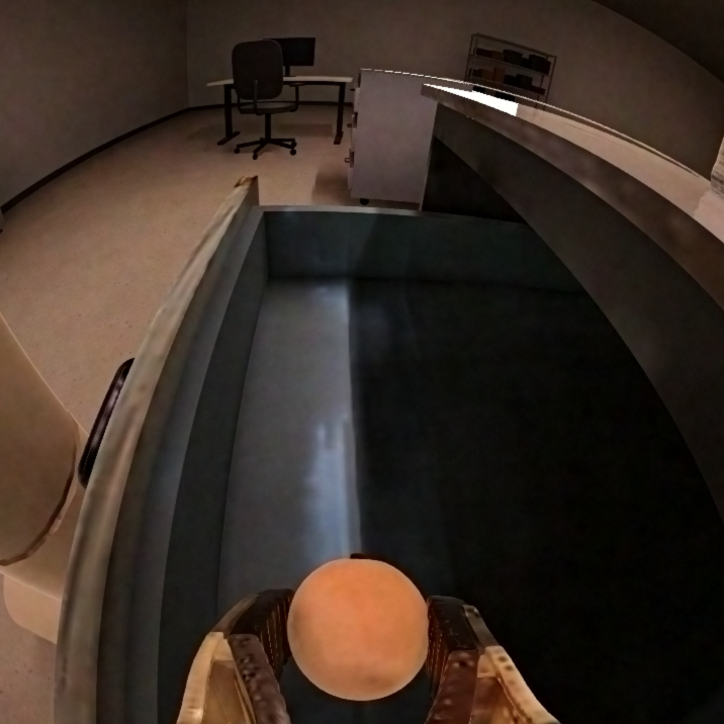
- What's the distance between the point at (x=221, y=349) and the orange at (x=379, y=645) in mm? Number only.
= 187
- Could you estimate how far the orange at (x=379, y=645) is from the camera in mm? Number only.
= 90
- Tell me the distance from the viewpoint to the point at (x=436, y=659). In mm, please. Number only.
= 90
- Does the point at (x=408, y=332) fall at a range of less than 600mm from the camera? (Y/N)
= Y
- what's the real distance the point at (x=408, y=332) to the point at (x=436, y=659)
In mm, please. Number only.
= 286
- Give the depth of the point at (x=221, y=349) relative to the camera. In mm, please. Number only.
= 221
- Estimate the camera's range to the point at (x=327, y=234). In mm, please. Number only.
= 364
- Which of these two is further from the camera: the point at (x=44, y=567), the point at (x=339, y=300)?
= point at (x=339, y=300)
